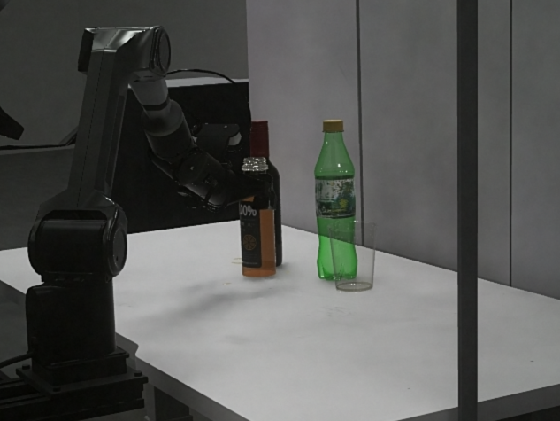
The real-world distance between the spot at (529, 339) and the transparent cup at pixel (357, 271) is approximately 0.3 m.
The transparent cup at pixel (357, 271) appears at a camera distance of 1.9 m.
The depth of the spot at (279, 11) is 2.4 m.
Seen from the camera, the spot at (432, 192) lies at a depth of 2.0 m.
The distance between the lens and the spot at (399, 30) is 2.1 m.
